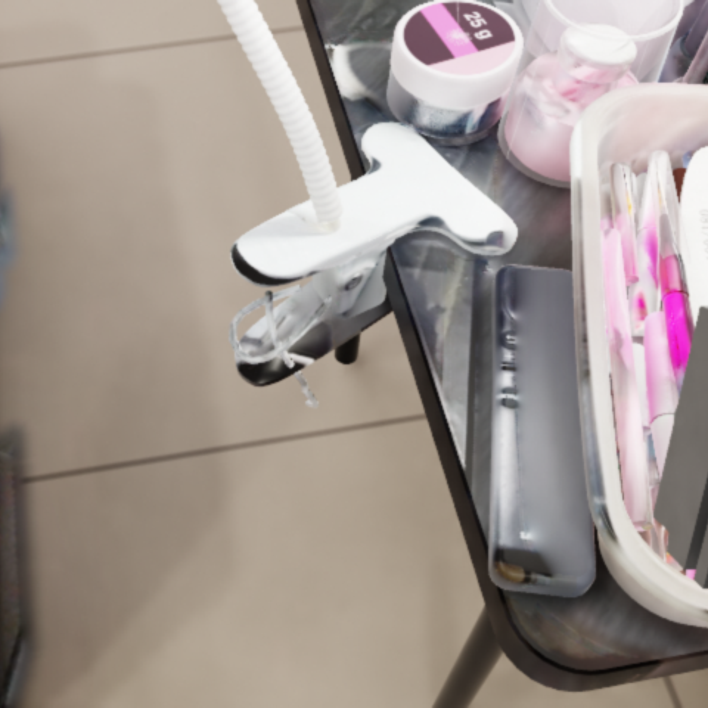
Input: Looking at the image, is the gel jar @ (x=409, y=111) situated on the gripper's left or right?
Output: right
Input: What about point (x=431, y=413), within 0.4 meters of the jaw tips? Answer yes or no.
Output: yes
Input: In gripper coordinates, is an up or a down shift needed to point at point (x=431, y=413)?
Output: down
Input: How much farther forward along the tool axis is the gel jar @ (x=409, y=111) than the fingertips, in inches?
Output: 13.0
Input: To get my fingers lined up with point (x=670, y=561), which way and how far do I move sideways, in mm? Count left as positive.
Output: -124
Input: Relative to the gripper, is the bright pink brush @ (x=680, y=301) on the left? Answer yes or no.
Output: no
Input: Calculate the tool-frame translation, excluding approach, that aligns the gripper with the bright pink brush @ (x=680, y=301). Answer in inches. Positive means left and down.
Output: -5.5, 3.4
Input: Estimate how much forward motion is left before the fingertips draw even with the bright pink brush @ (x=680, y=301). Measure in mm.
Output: 213
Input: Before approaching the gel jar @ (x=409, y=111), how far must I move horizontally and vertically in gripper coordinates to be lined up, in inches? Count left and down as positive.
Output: -2.6, 2.1
